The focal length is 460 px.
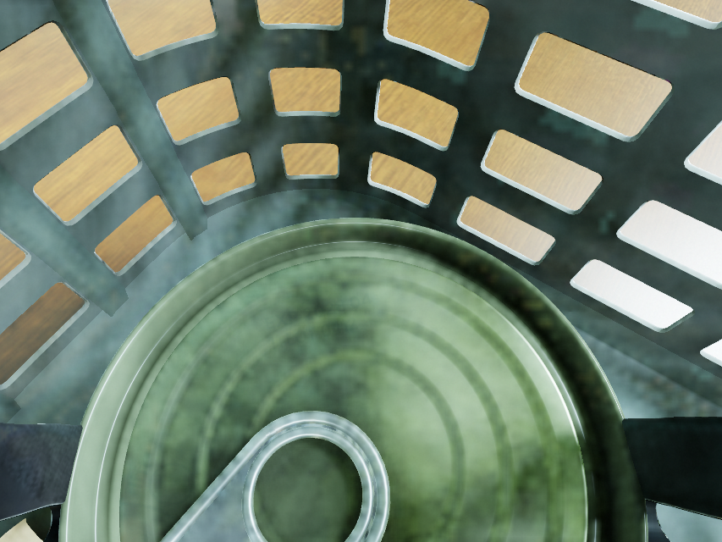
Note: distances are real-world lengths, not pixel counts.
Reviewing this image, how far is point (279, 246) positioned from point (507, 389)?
4.4cm

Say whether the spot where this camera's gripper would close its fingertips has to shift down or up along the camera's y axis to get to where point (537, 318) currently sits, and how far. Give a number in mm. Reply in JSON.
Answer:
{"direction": "up", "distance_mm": 26}

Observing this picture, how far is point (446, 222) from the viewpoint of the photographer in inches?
5.29

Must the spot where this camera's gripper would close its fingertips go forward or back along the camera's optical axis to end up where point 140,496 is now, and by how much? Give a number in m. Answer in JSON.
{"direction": "back", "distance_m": 0.018}

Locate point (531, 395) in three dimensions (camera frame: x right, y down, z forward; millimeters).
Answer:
(25, 19, 68)

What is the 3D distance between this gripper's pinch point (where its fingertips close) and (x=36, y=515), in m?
0.092

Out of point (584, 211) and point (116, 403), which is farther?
point (584, 211)

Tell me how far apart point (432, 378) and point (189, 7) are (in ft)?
0.854

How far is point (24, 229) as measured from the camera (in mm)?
92

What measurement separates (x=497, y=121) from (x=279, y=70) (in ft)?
0.523

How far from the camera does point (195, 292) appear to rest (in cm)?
7.5

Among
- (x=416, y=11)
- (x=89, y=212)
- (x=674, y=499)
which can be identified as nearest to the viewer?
(x=674, y=499)

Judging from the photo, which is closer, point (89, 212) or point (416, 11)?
point (89, 212)

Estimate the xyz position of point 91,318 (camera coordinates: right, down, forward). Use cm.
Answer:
(-7.1, 1.3, 11.9)

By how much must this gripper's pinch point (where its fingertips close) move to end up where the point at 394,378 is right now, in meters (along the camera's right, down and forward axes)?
(0.006, -0.017, -0.009)

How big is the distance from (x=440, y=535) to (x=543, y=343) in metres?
0.032

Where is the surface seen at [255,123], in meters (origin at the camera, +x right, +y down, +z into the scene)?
(-0.028, -0.038, 0.119)

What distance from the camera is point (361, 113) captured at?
0.118 meters

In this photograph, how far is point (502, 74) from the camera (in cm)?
9.3

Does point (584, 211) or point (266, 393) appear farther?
point (584, 211)

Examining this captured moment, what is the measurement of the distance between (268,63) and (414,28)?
0.170 meters

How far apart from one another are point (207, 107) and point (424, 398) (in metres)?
0.193

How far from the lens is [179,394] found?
0.068 meters

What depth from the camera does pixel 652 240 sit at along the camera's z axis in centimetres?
19.0

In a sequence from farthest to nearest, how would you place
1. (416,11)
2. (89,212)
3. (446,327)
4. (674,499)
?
(416,11) > (89,212) > (446,327) > (674,499)

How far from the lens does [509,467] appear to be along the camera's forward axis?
6.4cm

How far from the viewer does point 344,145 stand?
0.127m
